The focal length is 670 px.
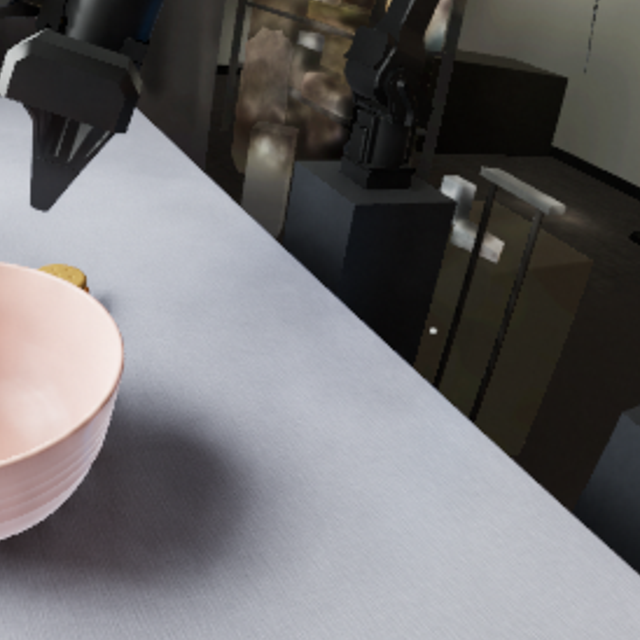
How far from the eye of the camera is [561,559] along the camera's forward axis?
298 mm

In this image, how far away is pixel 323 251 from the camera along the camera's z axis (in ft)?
2.45

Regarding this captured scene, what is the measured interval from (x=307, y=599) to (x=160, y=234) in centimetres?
35.4

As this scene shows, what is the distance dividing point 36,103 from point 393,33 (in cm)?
49.2

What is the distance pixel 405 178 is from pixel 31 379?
533 millimetres

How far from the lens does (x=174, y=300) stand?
17.75 inches

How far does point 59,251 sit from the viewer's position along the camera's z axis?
480mm

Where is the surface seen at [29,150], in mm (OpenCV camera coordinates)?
(-315, -177, 660)

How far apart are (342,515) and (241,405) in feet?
0.30

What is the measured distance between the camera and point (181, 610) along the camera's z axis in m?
0.25

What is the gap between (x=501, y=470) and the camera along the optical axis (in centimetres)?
35.2

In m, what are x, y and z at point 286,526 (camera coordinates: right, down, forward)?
(-0.015, 0.094, 0.296)

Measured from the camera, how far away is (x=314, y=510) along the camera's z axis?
12.11 inches

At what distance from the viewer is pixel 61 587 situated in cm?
24.1

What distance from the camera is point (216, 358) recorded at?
15.79 inches

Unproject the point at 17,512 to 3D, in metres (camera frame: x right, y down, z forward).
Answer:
(-0.106, 0.071, 0.215)
